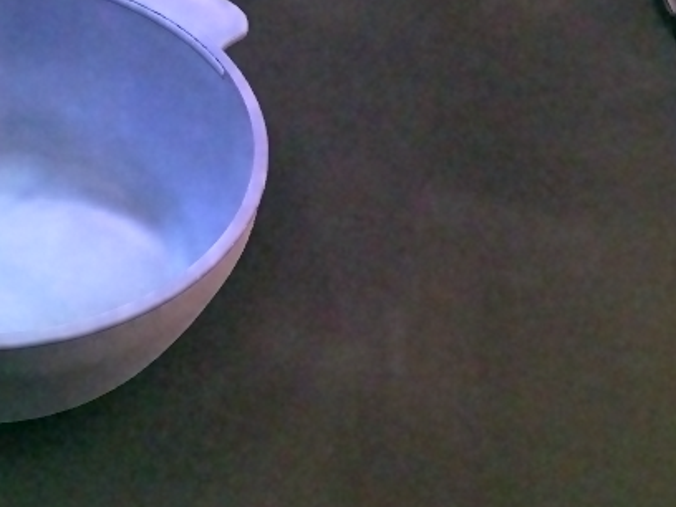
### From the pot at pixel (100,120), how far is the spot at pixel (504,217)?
121 millimeters.

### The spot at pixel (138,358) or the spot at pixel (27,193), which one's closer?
The spot at pixel (138,358).

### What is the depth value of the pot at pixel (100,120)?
283 millimeters.

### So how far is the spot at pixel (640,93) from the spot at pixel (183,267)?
186 millimeters.

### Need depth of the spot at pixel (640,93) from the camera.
369 millimeters.

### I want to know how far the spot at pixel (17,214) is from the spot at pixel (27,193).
8 millimeters.

